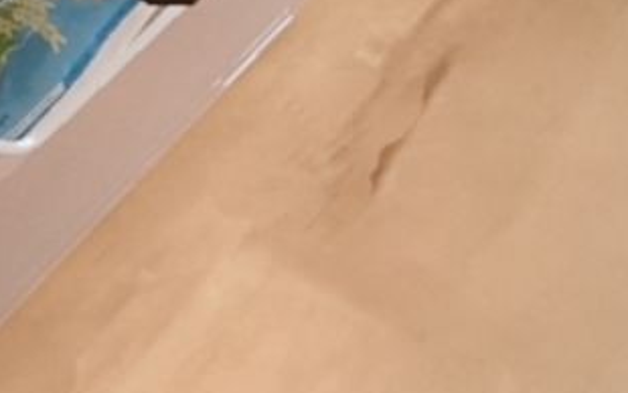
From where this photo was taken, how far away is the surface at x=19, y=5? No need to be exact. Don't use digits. thirty-four centimetres
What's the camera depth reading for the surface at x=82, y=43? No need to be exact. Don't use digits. thirty-four centimetres
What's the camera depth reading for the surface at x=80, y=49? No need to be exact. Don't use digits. thirty-four centimetres
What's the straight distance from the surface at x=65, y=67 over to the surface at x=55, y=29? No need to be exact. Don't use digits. one centimetre
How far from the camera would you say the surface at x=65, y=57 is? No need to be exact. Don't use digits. thirty-four centimetres
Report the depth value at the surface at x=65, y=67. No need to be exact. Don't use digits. thirty-four centimetres
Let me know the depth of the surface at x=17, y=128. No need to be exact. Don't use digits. thirty-three centimetres
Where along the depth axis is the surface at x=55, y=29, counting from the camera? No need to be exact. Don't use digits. thirty-four centimetres
